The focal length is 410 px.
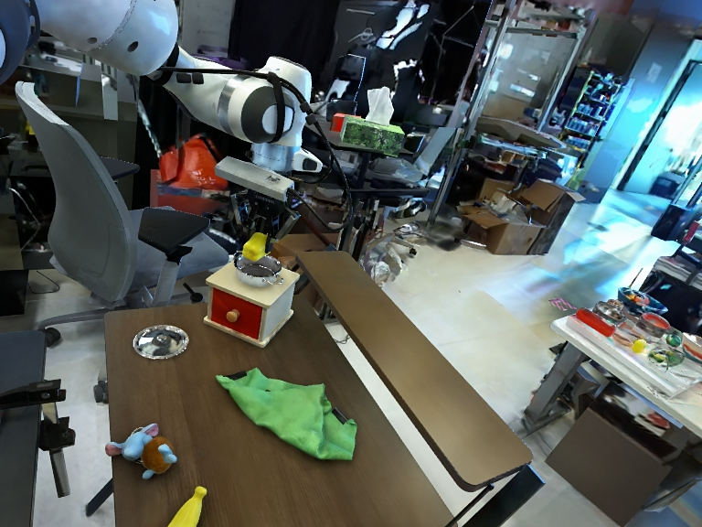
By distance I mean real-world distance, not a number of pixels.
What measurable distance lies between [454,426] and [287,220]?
46.4 cm

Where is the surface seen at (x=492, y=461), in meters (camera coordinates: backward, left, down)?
(-0.589, -0.202, 0.283)

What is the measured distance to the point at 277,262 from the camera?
90.2 cm

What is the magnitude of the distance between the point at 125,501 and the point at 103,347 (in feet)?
4.28

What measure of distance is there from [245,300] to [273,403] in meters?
0.21

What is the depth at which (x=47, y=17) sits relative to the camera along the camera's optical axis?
0.36m

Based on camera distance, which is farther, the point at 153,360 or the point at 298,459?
the point at 153,360

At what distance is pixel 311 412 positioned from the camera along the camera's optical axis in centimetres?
72.1

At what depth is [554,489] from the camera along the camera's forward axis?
159.6 centimetres

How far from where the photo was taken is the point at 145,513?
1.772ft

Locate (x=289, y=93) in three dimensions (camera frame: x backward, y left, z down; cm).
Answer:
(-66.6, 10.0, -27.5)

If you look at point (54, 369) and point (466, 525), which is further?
point (54, 369)

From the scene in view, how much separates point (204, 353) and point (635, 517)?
5.813 feet

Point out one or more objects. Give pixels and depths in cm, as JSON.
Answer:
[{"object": "green cloth", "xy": [296, 423], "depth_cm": 69.8}, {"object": "wooden box", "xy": [239, 318], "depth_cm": 85.7}, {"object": "metal pot lid", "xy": [174, 338], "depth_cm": 82.1}, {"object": "yellow banana", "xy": [192, 517], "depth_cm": 52.3}, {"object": "plush toy", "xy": [161, 454], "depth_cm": 57.3}, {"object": "yellow pepper", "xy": [256, 243], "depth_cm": 82.2}]

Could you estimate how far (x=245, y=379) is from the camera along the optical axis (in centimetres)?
77.7

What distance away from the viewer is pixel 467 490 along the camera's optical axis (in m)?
0.55

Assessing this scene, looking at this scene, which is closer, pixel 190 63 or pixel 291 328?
pixel 190 63

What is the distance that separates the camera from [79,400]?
142.7cm
